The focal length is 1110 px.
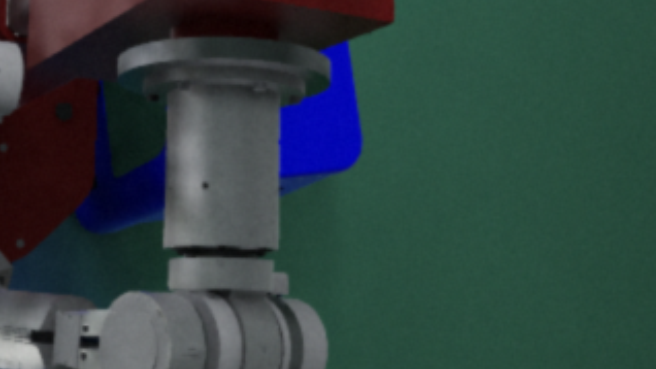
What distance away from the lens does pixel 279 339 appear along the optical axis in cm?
77.0

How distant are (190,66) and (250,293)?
162mm

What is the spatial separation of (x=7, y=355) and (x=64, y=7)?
0.272m

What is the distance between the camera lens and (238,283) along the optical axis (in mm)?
756

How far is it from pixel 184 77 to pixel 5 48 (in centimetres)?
13.9

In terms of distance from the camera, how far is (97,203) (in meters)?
1.910

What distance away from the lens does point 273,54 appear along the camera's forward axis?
0.742 meters

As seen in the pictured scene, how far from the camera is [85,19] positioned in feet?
2.687

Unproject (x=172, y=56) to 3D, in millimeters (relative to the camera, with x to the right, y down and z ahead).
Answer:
(-104, -85, 737)

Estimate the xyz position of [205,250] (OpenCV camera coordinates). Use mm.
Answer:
(-84, 45, 762)

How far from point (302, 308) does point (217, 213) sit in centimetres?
11.1

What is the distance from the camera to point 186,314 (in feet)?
2.372

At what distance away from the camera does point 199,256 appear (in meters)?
0.769

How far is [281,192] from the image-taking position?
1.903 metres

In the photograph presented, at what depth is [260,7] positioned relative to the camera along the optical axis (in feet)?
2.452

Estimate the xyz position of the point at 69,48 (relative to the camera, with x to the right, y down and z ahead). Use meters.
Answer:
(-0.203, -0.106, 0.855)

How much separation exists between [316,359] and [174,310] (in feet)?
0.441
